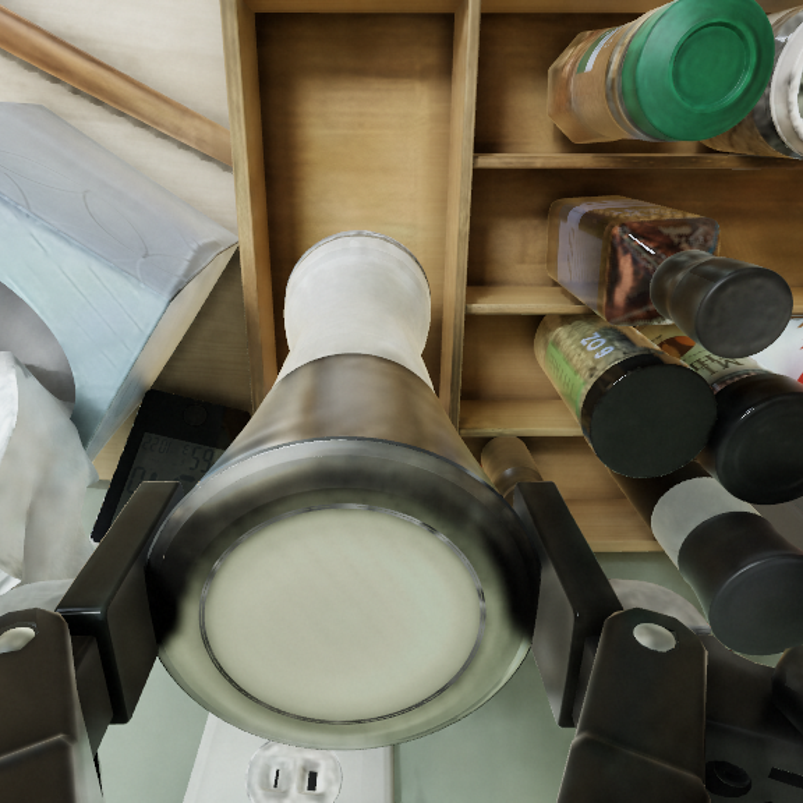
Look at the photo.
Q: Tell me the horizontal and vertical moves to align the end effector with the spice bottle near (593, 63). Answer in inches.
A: right 3.4, up 3.7
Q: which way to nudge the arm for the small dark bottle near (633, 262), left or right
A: right
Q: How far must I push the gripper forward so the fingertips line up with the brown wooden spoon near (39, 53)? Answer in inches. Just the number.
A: 8.4
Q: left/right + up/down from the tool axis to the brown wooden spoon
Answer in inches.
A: left 5.6, up 4.0
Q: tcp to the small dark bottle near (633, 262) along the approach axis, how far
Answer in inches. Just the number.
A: 4.6
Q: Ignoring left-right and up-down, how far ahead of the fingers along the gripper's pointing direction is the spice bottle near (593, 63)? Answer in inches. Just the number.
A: 5.9
